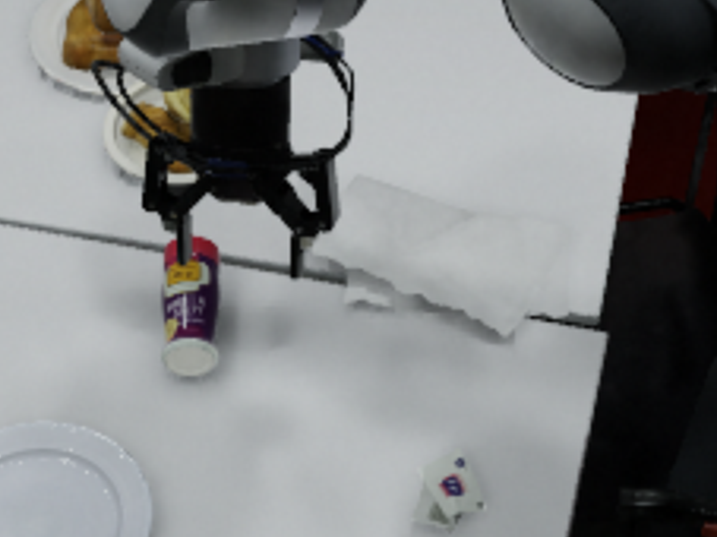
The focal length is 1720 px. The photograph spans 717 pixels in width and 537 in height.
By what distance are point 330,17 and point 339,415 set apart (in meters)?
0.397

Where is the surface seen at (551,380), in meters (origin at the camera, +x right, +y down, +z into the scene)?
(0.162, 0.095, 1.449)

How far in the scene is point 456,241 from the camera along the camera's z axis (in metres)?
1.545

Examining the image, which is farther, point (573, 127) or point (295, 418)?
point (573, 127)

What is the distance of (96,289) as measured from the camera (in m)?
1.515

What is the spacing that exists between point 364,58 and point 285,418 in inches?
17.52

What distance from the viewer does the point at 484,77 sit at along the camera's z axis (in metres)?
1.695

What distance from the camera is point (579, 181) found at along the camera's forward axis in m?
1.602

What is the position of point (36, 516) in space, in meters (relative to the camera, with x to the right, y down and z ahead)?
(-0.257, 0.198, 1.356)

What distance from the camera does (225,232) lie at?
156.0 cm

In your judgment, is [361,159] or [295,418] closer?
[295,418]

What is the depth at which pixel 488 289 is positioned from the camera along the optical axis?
59.12 inches

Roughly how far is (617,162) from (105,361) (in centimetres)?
51.4

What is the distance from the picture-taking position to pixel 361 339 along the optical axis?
147.8cm

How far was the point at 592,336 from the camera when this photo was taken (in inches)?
58.31

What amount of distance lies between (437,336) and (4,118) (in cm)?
48.9
